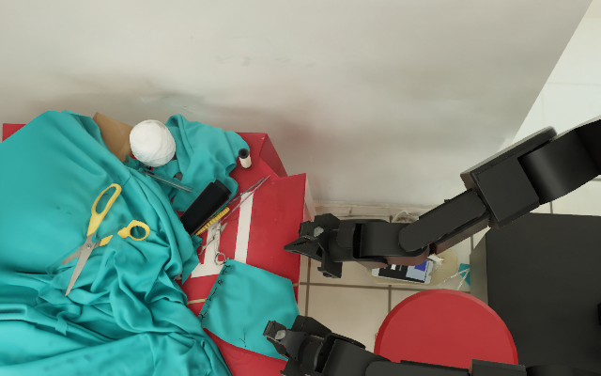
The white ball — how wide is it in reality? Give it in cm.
8 centimeters
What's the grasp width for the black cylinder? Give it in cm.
4 centimeters
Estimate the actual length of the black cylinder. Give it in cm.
11 centimeters
